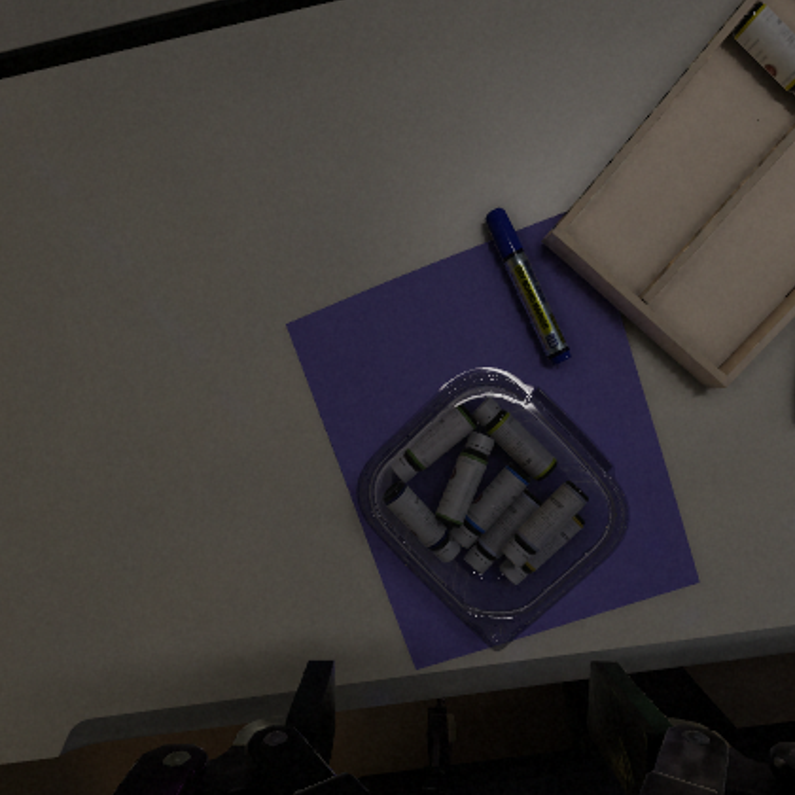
Question: What lateral offset separates the clear plastic box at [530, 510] from the gripper's fingertips, in meters?
Answer: 0.084 to the right

Question: Verify: TCP axis passes within 0.04 m of the spot at [354, 555].
Answer: No.

Question: Does the spot at [252, 335] lie left or right of the jaws?
Answer: left

